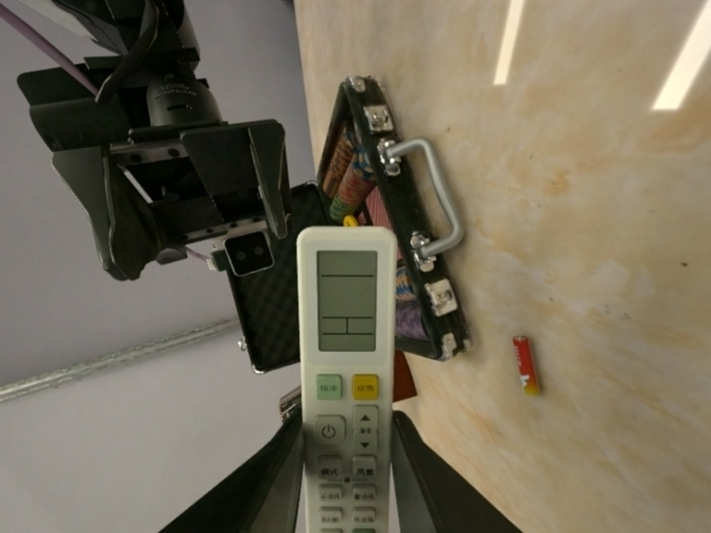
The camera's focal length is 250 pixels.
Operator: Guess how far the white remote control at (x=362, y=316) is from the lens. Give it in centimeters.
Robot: ~9.2 centimeters
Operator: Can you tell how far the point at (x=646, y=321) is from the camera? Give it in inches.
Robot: ~4.8 inches
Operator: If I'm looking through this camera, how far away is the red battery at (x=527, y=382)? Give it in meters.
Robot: ~0.184 meters
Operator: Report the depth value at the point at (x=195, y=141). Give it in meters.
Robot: ~0.154 meters
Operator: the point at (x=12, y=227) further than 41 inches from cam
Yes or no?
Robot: No
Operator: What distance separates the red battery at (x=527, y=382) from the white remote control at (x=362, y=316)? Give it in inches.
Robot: ~6.6 inches
